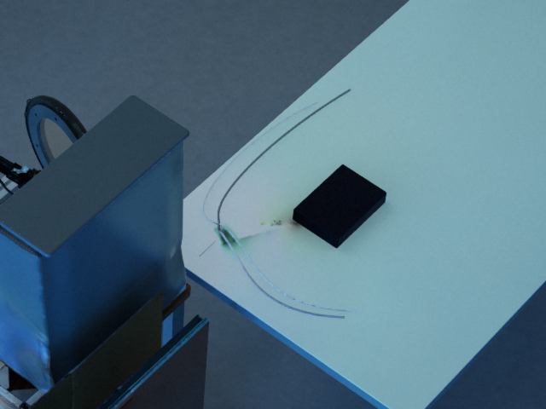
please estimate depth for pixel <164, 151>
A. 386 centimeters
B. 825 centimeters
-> A.
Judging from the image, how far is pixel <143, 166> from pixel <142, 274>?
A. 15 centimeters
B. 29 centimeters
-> B.
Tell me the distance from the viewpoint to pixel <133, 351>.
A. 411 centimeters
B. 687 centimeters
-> A.
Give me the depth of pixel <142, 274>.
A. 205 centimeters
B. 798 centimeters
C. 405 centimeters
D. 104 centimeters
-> C.
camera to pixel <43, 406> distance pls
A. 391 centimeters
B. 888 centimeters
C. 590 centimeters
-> A.
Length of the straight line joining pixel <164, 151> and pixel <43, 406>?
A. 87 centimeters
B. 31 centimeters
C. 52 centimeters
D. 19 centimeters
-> C.
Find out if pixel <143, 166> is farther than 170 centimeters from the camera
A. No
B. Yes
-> B.
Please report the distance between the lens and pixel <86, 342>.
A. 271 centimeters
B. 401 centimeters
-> B.
